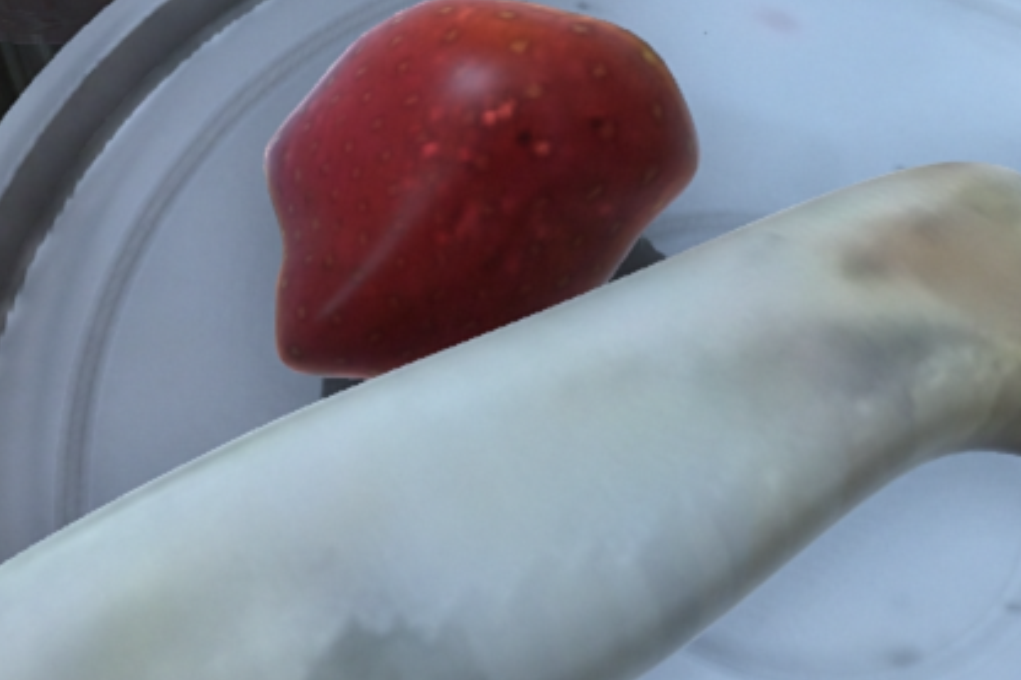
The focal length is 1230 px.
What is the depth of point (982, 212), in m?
0.117
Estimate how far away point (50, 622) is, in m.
0.085
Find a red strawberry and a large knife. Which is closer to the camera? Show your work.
Red strawberry: pixel (386, 173), depth ≈ 11.3 cm
Large knife: pixel (288, 676), depth ≈ 8.4 cm
Compare the depths: 8.4 < 11.3
Closer to the camera: large knife
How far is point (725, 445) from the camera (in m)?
0.098
